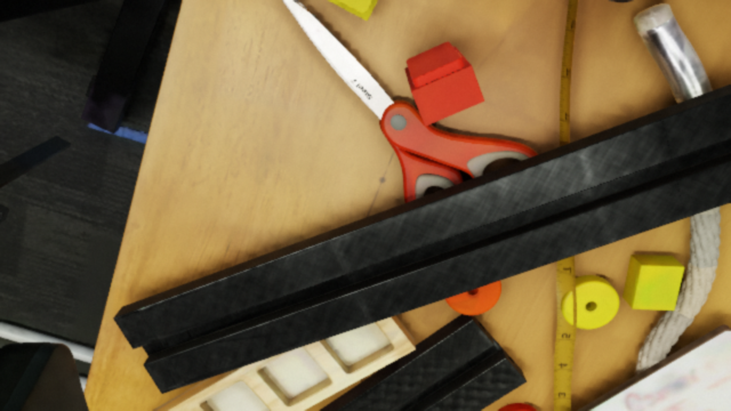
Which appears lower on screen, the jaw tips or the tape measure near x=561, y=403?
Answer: the tape measure near x=561, y=403
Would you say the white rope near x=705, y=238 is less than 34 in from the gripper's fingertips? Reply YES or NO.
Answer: YES
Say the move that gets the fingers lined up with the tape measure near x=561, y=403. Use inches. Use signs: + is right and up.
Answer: (5.2, -11.2)
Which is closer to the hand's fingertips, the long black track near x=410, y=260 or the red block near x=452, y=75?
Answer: red block
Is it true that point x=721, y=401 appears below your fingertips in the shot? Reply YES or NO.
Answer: YES
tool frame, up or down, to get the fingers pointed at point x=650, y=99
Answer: down
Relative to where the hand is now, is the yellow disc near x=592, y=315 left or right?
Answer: right
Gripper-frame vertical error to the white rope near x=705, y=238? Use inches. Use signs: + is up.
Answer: -5.9
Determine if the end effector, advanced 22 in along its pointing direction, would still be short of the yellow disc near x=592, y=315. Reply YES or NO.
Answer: NO
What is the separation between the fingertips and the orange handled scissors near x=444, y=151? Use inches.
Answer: 11.5
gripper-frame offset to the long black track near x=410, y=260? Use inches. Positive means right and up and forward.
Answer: (0.9, -6.5, 10.1)
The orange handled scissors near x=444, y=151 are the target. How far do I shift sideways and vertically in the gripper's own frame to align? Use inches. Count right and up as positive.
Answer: (1.6, -3.9)
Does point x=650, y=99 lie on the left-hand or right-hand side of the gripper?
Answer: right
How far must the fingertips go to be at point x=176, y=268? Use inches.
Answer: 14.0
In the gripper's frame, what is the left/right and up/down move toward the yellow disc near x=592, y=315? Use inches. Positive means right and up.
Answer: (5.6, -8.2)
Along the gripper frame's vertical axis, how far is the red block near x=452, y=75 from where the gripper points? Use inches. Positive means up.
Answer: -1.5
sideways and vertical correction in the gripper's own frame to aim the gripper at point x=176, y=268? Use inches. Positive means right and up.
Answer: (-5.1, -7.3)
